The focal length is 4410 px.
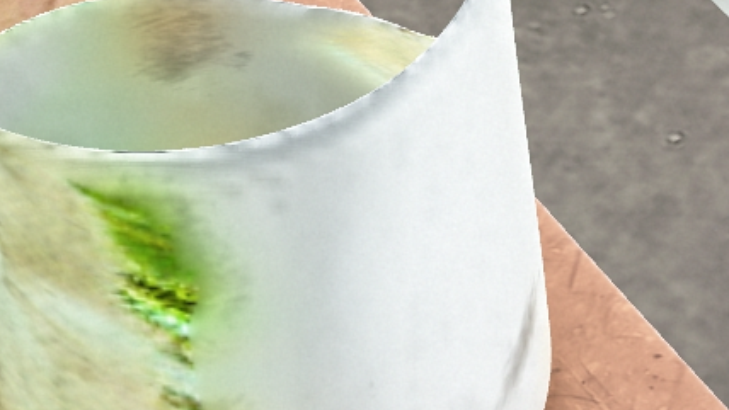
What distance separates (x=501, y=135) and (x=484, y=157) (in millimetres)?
14

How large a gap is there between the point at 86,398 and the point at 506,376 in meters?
0.151

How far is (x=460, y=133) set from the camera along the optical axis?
143.5 cm

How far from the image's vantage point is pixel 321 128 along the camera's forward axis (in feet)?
4.557

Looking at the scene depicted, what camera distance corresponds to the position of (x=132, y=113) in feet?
5.324

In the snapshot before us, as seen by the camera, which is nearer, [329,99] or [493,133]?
[493,133]

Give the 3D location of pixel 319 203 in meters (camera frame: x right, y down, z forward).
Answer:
(-0.014, -0.001, 1.412)

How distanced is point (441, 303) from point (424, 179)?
0.194 feet

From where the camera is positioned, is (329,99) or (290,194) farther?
(329,99)

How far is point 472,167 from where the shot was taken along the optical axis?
4.759 ft

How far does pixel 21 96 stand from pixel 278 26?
9.9 centimetres

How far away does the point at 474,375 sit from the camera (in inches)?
59.40

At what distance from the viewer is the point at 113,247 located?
56.19 inches

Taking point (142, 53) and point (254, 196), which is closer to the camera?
point (254, 196)

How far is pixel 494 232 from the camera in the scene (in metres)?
1.483

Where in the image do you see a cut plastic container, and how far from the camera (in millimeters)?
(189,206), 1407 millimeters

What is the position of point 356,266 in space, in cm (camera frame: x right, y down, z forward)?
(-0.3, 2.0, 143.5)

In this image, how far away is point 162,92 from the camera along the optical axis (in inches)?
63.89
